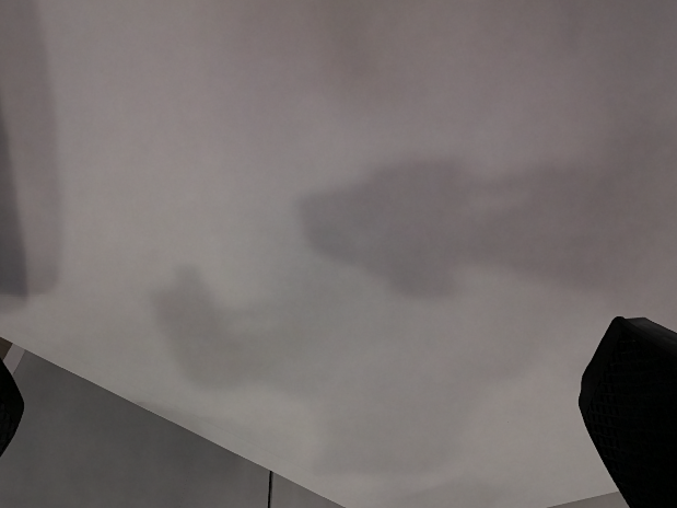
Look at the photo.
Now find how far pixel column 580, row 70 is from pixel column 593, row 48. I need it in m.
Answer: 0.006 m.
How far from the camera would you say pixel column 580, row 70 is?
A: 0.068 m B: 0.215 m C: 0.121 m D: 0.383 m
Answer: C: 0.121 m
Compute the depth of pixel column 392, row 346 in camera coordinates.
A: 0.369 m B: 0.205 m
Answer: B: 0.205 m
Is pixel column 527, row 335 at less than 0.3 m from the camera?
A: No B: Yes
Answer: B: Yes
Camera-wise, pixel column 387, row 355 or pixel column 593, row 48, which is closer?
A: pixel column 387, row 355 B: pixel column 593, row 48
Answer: B: pixel column 593, row 48
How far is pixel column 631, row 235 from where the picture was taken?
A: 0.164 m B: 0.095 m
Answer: A: 0.164 m
